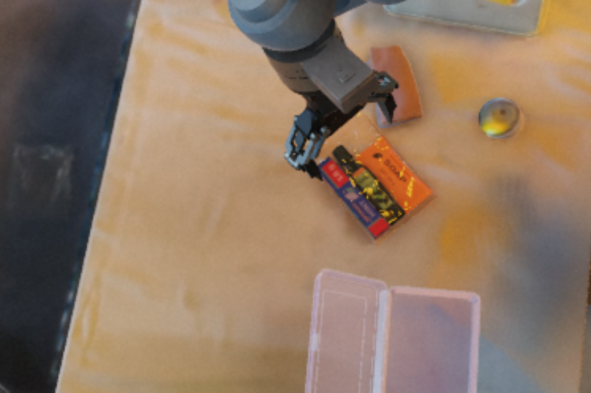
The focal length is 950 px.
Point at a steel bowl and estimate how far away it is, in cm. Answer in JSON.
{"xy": [509, 117], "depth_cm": 117.4}
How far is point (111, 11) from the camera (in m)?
2.068
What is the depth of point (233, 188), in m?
1.221
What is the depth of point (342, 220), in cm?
119.1
